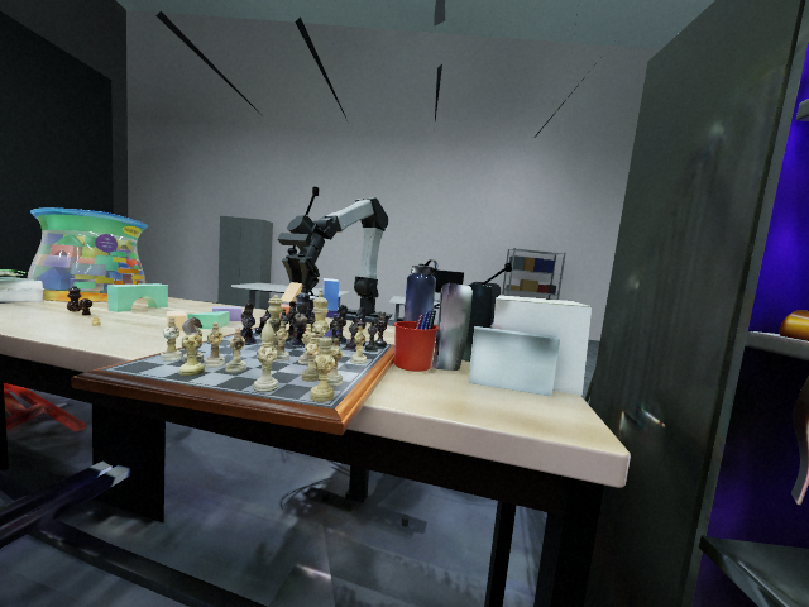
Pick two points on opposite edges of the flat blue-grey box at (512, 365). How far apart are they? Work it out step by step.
True span: about 10.3 cm
Edge pixels: (510, 389), (517, 331)
Apparent span = sqrt((517 - 510)^2 + (389 - 331)^2) = 58 px
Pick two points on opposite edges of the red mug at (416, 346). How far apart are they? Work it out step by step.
True span: about 7.8 cm
Edge pixels: (394, 346), (434, 346)
Apparent span = 434 - 394 = 40 px
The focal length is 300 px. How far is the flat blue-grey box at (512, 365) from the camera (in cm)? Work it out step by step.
Depth = focal length * true span / apparent span = 300 * 10.3 / 58 = 53.3 cm
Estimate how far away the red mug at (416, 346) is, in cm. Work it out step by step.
Depth = focal length * true span / apparent span = 300 * 7.8 / 40 = 58.5 cm
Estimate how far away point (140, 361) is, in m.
0.463
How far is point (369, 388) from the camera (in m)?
0.450
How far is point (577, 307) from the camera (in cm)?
52.7
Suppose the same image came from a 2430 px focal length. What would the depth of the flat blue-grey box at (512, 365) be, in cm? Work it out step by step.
Depth = focal length * true span / apparent span = 2430 * 10.3 / 58 = 431.5 cm
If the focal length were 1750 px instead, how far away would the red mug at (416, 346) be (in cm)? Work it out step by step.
Depth = focal length * true span / apparent span = 1750 * 7.8 / 40 = 341.2 cm
